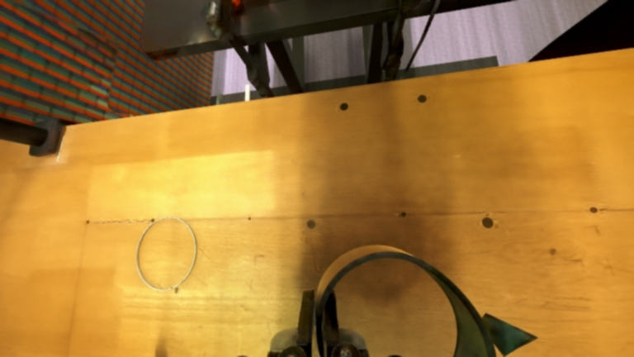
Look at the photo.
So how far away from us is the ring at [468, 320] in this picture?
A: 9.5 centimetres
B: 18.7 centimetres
A
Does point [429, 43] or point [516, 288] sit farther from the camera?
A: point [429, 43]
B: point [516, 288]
A
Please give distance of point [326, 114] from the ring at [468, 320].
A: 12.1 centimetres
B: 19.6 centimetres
B
